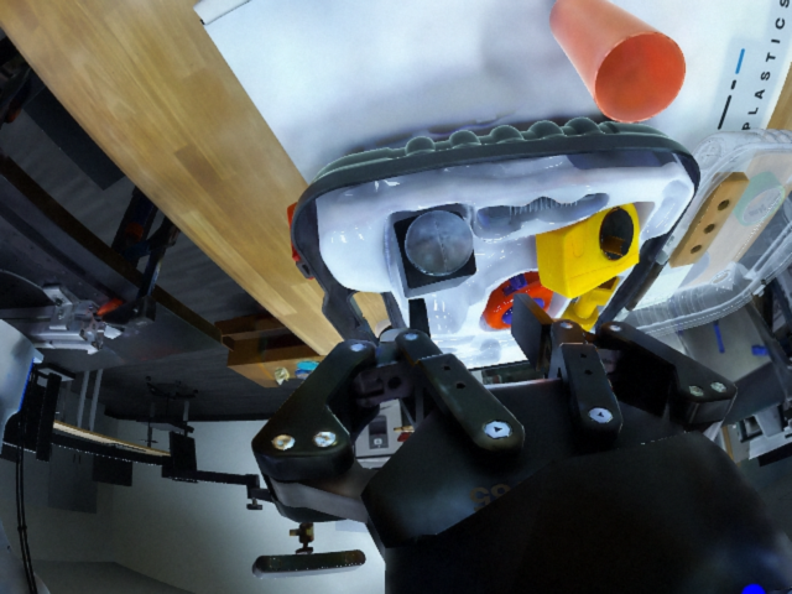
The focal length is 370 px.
Please identify which of the spot at pixel (410, 62) and the spot at pixel (715, 104) is closest to the gripper fingertips.
The spot at pixel (410, 62).
how far is the spot at pixel (215, 120) in front of gripper along the direction its pointing
No need to be exact.
About 6 in.
left or right to line up w/ the spot at pixel (215, 120)?
Left.
on the wrist cam picture how far up or down is the spot at pixel (215, 120) from where the fingers aim
No need to be exact.
Up by 5 in.
